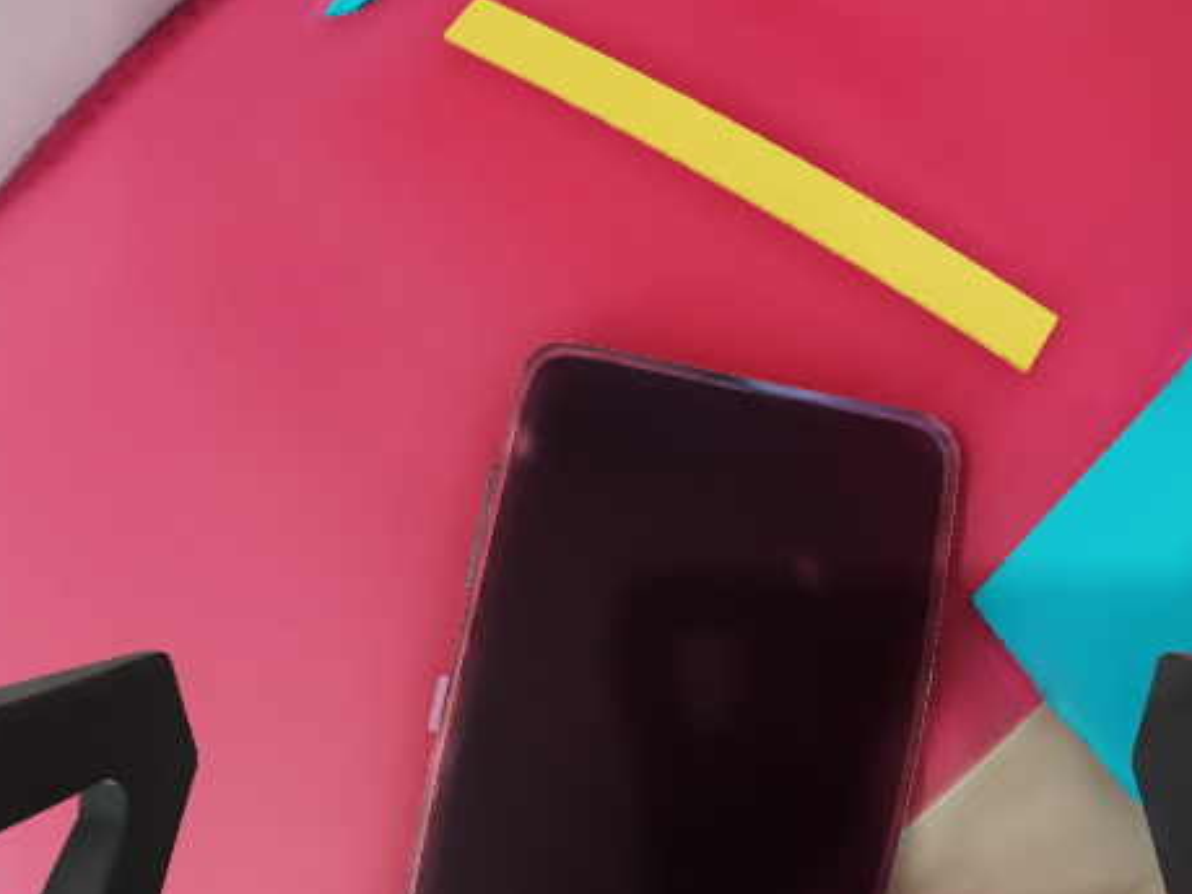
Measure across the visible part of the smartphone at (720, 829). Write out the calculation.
Real size ~ 8.0 cm
Edge pixels: (428, 770), (893, 865)
Size in pixels = sqrt((893 - 428)**2 + (865 - 770)**2) = 475 px
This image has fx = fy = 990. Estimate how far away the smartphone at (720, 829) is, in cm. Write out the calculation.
Distance = focal length * real size / size in pixels = 990 * 8.0 / 475 = 16.7 cm
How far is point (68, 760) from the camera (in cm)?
7.0
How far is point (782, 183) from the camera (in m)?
0.18
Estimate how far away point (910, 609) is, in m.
0.16
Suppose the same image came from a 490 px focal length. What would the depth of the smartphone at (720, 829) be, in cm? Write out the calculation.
Distance = focal length * real size / size in pixels = 490 * 8.0 / 475 = 8.3 cm
